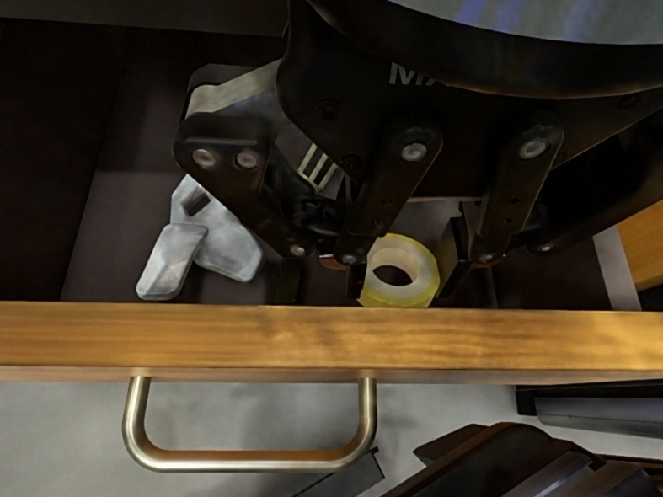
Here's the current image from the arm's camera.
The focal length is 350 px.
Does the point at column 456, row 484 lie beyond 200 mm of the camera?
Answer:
no
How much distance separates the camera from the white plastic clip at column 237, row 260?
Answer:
205 mm
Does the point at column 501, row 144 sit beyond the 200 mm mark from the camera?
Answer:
no
